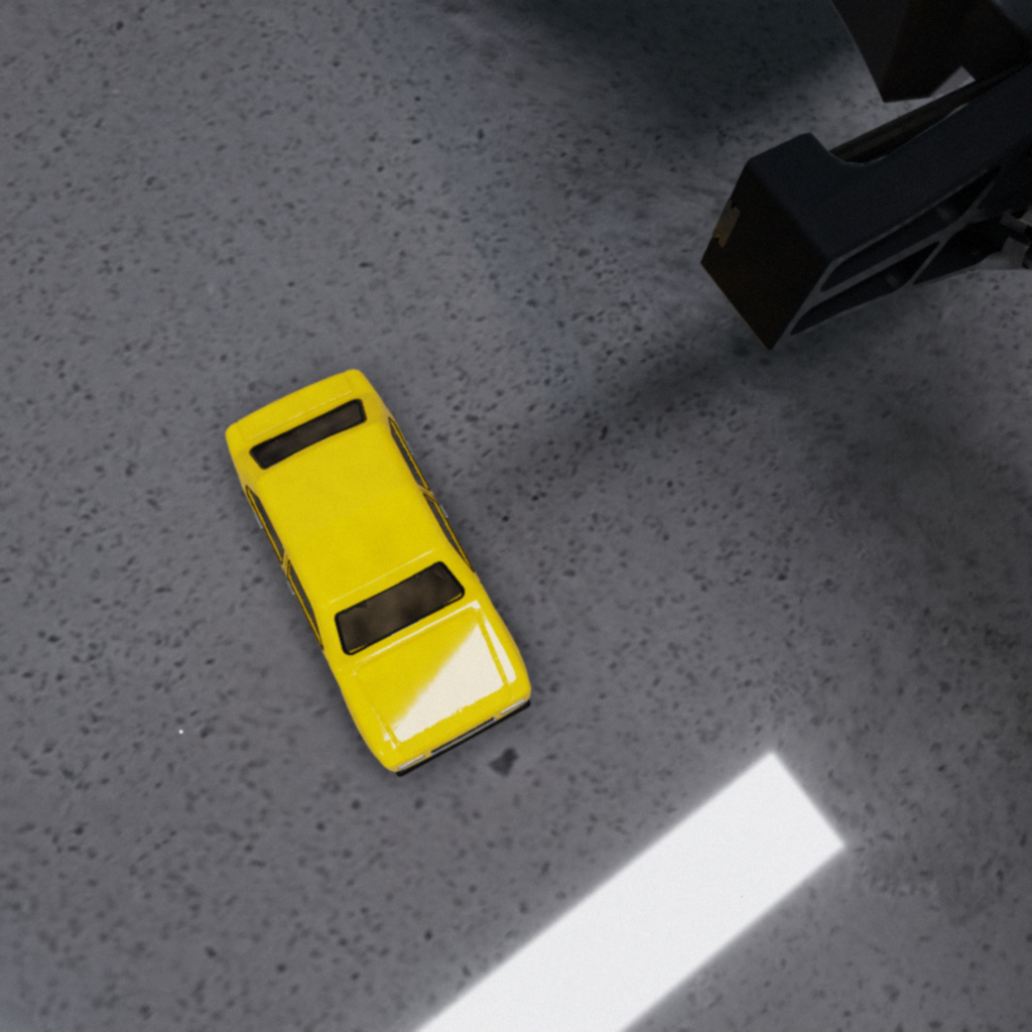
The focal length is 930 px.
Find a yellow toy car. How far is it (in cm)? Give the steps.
Location: (333, 462)
Opposite edges: (290, 394), (464, 742)
Size in the image = √((464 − 290)² + (742 − 394)²) = 389 px
Real size ≈ 10.4 cm
Distance from the camera = focal length × real size / size in the image = 930 × 10.4 / 389 = 24.9 cm
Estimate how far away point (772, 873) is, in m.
0.244
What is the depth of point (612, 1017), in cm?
23.3
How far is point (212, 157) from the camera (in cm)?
30.6
